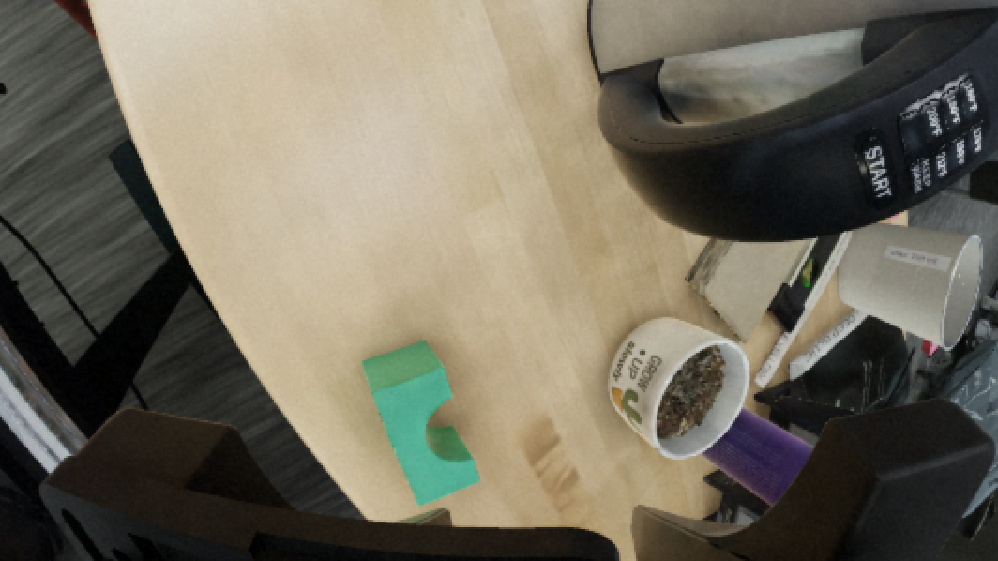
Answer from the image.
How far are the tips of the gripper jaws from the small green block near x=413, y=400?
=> 10.7 cm.
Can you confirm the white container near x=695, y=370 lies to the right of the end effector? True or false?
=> True.
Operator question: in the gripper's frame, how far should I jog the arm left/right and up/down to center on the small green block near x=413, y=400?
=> Left: 6.0 cm, down: 1.9 cm.
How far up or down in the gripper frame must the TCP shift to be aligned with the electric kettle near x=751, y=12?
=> Up: 15.2 cm.
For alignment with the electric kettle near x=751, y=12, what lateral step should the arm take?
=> Right: 8.3 cm.
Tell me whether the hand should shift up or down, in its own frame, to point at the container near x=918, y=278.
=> Down.
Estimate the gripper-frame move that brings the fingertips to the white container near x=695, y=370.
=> Right: 9.8 cm, down: 5.5 cm, forward: 16.1 cm.
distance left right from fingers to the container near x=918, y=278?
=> Right: 30.7 cm.
